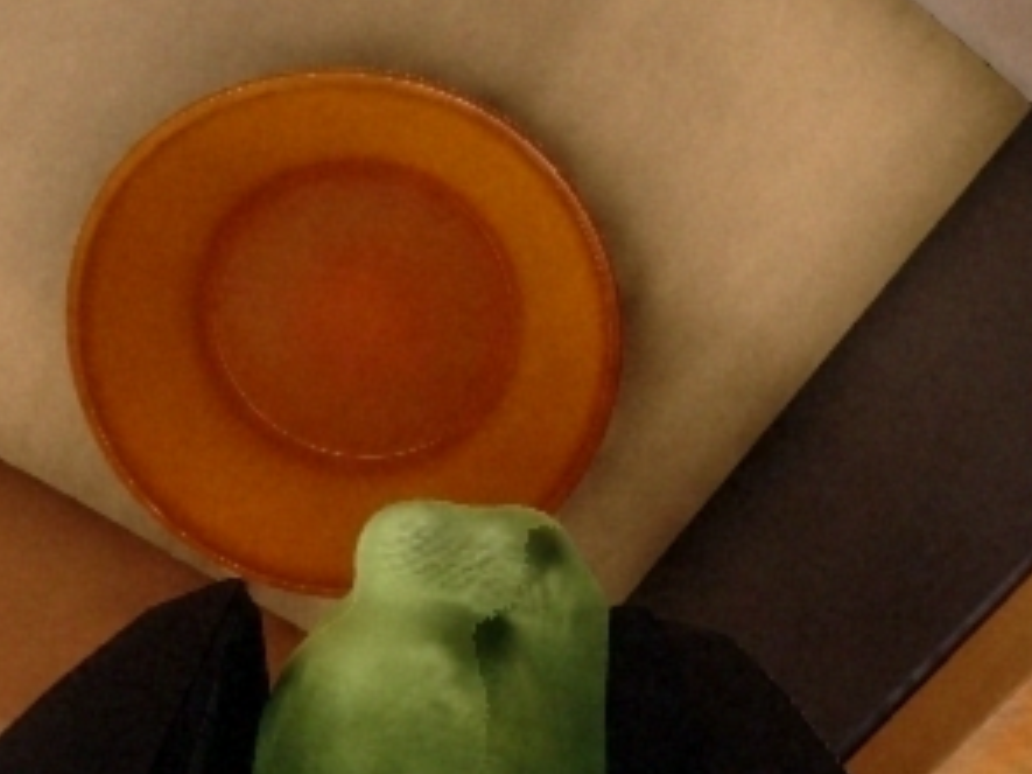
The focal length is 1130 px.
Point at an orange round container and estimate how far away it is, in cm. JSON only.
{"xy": [295, 369], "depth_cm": 18.9}
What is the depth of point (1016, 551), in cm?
12.5
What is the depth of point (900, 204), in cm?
18.2
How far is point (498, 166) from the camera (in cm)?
16.1
